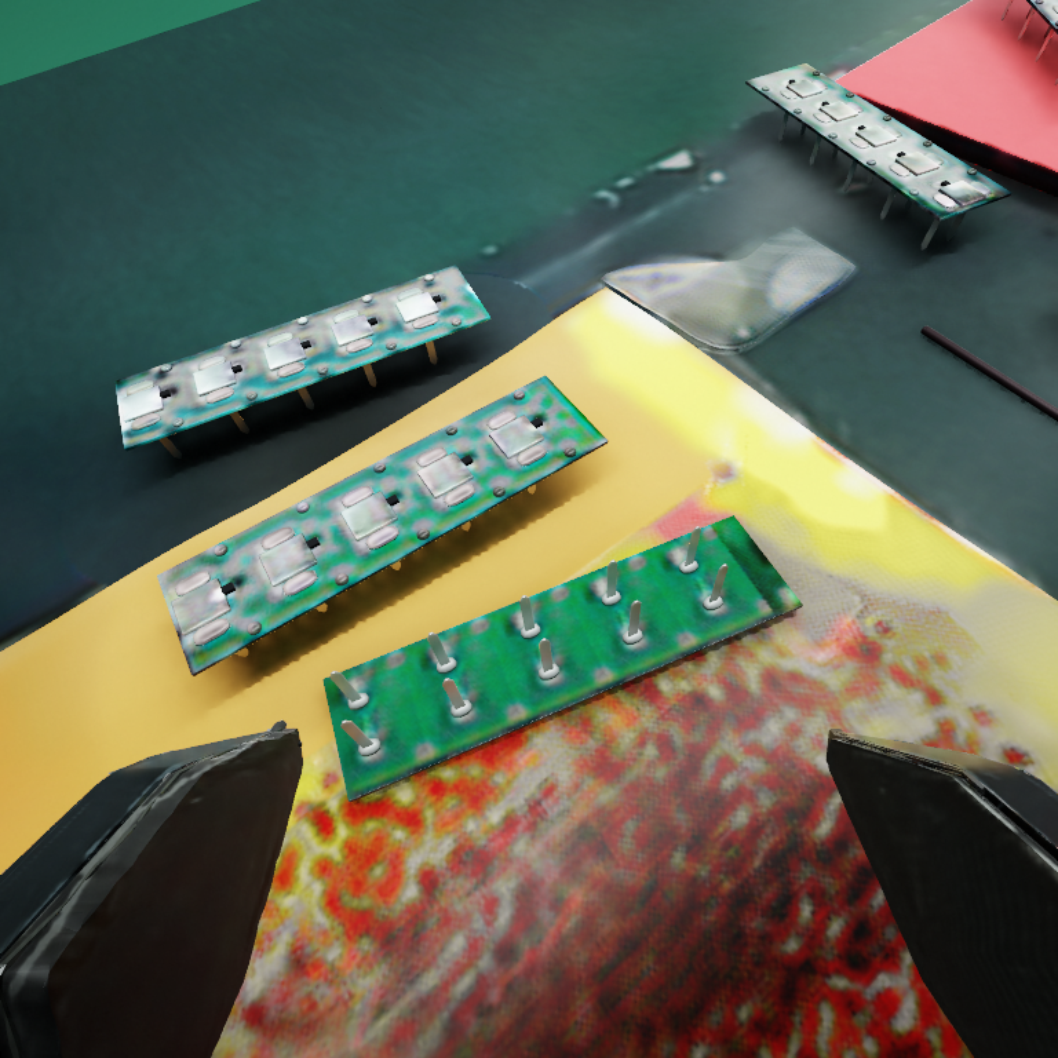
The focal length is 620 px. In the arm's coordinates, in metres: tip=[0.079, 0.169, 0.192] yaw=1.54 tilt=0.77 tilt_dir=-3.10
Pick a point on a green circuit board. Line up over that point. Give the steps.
Green circuit board: at (515, 685)
Going straight down, the gripper lands at: (566, 819)
Offset right in the picture ≈ -0.015 m
Offset up in the picture ≈ 0.039 m
Picture right, in the arm's axes = (cos(yaw), sin(yaw)) = (cos(1.54), sin(1.54)) = (0.031, 1.000)
Picture up, in the arm's axes = (-sin(yaw), cos(yaw)) = (-1.000, 0.031)
Move = offset right × picture right + offset up × picture up = -0.015 × (0.031, 1.000) + 0.039 × (-1.000, 0.031) = (-0.039, -0.014) m
Target = tip + move = (0.079, 0.169) + (-0.039, -0.014) = (0.040, 0.155) m
Distance to move = √((-0.039)² + (-0.014)²) = 0.041 m
Already lined up (within 0.02 m)? 0.041 ≥ 0.02, so no
